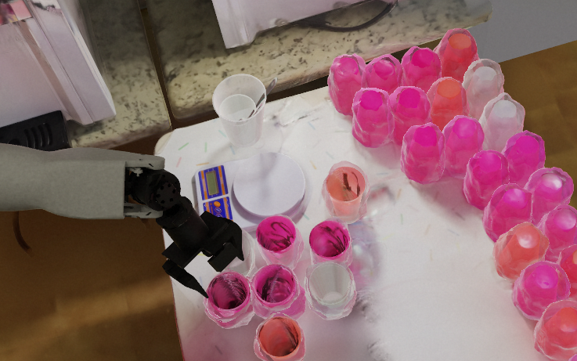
Distance (the clear utensil cup at pixel (228,105), the orange wrapped cup at pixel (350,182)): 0.30 m
depth at the pink drizzled cup at pixel (272,282): 1.72 m
the surface at (335,234) to the pink drizzled cup at pixel (272,282) dist: 0.15 m
point-to-point distance the surface at (283,180)–the surface at (248,214): 0.10 m
the surface at (237,304) to the surface at (100,184) dist: 0.48 m
estimated depth of the orange wrapped cup at pixel (350,182): 1.79 m
